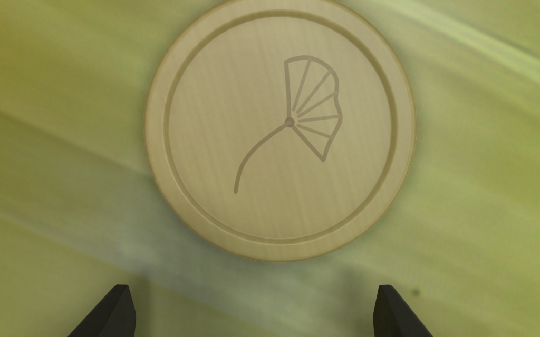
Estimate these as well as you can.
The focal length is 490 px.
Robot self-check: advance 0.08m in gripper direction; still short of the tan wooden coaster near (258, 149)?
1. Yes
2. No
2. No
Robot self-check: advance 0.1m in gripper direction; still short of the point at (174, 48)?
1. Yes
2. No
2. No
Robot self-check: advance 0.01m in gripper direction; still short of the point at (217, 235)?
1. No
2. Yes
2. Yes
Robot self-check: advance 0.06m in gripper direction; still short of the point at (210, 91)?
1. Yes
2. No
2. No
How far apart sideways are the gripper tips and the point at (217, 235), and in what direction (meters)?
left 0.011m
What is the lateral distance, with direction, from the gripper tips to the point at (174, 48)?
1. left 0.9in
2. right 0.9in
1. left 0.9in
